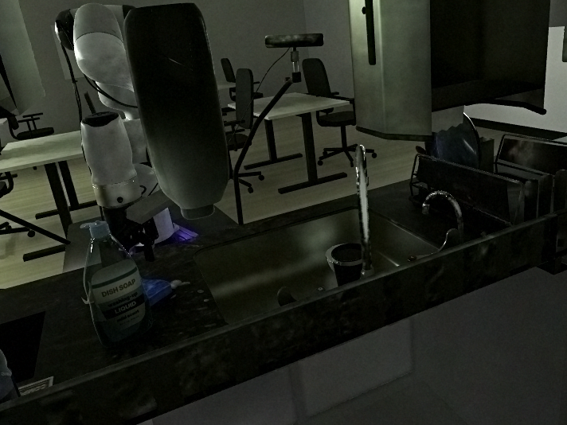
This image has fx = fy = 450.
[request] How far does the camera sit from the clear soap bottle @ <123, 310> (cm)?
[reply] 85.1 centimeters
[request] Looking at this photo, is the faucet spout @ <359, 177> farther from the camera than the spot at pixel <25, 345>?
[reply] No
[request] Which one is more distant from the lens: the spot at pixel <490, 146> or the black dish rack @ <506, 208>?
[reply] The spot at pixel <490, 146>
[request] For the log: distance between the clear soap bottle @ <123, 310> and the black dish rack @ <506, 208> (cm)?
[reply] 81.7 centimeters
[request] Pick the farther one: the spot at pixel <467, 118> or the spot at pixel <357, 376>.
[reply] The spot at pixel <357, 376>
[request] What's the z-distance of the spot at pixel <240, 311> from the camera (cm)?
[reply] 117.9 centimeters
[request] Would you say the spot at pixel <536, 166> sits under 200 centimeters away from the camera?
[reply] Yes
